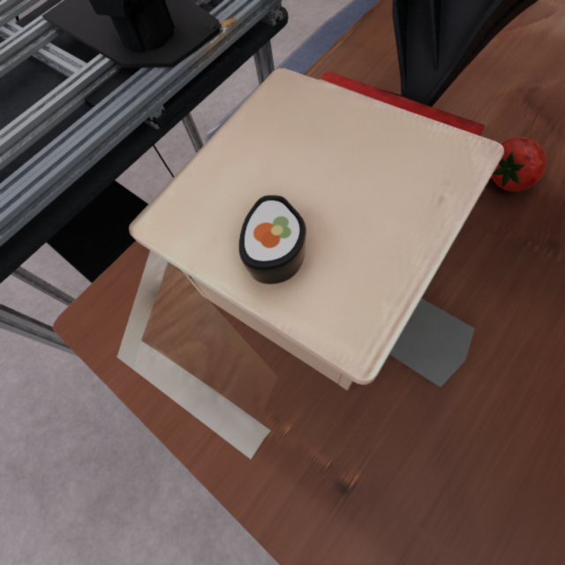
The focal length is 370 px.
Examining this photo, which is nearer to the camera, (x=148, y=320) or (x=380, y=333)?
(x=380, y=333)

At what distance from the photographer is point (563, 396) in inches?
9.50

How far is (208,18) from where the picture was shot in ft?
1.363

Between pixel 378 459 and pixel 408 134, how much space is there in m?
0.203

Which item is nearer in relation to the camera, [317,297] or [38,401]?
[317,297]

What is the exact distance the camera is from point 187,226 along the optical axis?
202mm

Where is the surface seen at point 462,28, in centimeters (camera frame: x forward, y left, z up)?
(22.3, -11.0, 15.5)

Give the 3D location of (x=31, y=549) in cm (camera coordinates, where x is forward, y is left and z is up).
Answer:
(85.3, 58.5, -62.2)

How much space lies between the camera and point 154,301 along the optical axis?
0.305 m

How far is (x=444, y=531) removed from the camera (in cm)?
21.9

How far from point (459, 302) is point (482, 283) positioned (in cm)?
2.4

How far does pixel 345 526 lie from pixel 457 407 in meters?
0.105

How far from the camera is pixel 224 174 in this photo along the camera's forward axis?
215mm

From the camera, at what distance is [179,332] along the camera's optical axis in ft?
0.956

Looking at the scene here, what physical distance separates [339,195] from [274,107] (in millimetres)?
81

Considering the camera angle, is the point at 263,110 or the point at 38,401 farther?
the point at 38,401

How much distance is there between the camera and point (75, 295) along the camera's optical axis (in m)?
1.125

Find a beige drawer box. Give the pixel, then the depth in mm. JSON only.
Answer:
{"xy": [350, 153], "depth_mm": 210}
